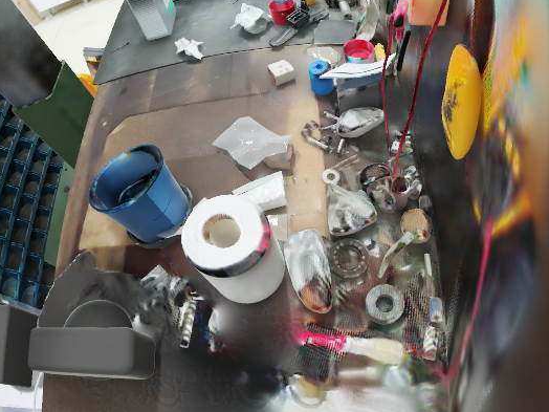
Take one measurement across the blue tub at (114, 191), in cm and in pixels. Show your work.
Physical span ~ 10.0 cm
Edge pixels: (121, 226), (168, 169)
Span in the image = sqrt((168 - 121)**2 + (226 - 169)**2) = 74 px
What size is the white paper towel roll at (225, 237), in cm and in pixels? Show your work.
Physical span ~ 14.8 cm
Edge pixels: (192, 208), (279, 284)
Span in the image = sqrt((279 - 192)**2 + (284 - 208)**2) = 116 px
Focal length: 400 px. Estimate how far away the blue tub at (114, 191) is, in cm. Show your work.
Depth = focal length * physical span / span in the image = 400 * 10.0 / 74 = 54.1 cm
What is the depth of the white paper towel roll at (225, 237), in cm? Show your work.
Depth = focal length * physical span / span in the image = 400 * 14.8 / 116 = 51.0 cm
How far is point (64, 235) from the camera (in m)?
0.640
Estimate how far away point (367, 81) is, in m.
0.523
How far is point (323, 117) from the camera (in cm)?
60.1
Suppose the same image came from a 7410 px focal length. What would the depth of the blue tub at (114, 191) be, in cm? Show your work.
Depth = focal length * physical span / span in the image = 7410 * 10.0 / 74 = 1001.4 cm
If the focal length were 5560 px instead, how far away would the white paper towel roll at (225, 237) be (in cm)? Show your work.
Depth = focal length * physical span / span in the image = 5560 * 14.8 / 116 = 709.4 cm
